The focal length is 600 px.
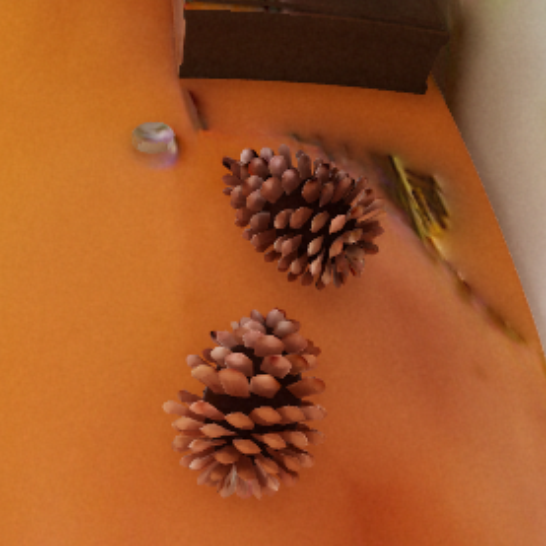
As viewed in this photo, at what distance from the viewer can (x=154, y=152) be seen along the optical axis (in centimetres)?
36.9

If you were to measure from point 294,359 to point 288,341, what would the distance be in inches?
0.49

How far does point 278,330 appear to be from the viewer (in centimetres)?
25.3

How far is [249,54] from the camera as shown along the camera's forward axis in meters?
0.41

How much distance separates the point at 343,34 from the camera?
406 mm

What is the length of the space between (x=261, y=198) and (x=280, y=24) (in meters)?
0.16

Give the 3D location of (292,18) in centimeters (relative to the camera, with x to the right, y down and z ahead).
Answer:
(1.6, -17.6, 38.7)

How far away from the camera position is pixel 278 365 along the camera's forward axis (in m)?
0.23

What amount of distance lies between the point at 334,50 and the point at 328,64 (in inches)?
0.52

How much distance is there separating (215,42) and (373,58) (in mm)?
118

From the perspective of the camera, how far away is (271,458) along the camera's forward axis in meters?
0.23

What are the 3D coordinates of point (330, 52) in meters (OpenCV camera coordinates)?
(0.043, -0.163, 0.418)

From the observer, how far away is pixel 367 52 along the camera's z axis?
422mm

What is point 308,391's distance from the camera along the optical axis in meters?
0.23

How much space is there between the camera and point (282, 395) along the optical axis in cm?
23.3

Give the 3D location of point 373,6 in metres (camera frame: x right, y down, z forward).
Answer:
(0.075, -0.194, 0.401)

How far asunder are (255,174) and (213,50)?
14.9 cm

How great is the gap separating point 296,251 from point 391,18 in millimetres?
213
